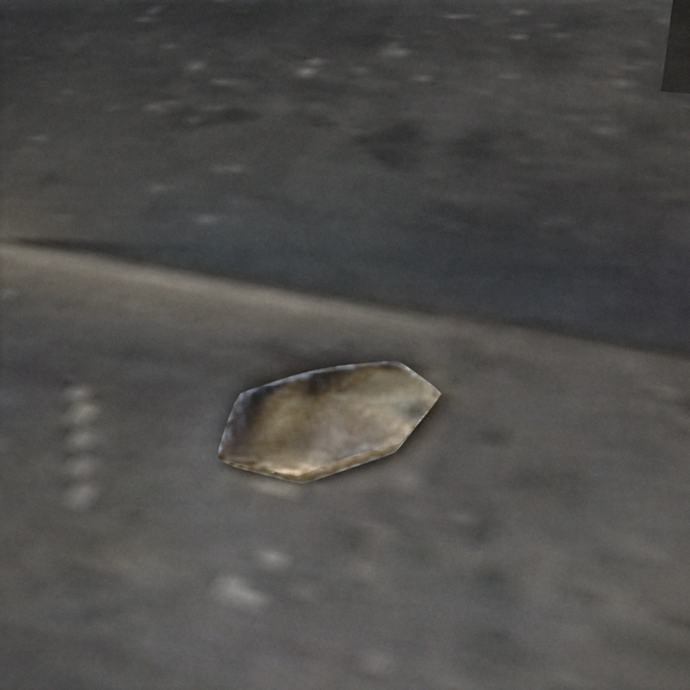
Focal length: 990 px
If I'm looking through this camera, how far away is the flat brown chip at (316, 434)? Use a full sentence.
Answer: Relative to the camera, the flat brown chip at (316, 434) sits at a depth of 221 millimeters.
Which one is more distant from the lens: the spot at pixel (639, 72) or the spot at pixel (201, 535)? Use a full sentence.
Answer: Of the two, the spot at pixel (639, 72) and the spot at pixel (201, 535), the farther is the spot at pixel (639, 72).
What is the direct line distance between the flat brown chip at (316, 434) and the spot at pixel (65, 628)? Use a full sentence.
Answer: Going straight from the flat brown chip at (316, 434) to the spot at pixel (65, 628) covers 66 millimeters.
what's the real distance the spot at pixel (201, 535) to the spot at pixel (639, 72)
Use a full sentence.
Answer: The vector from the spot at pixel (201, 535) to the spot at pixel (639, 72) has a length of 231 millimeters.
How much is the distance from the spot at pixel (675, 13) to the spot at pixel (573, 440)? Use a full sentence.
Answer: Between the spot at pixel (675, 13) and the spot at pixel (573, 440), the distance is 92 millimeters.
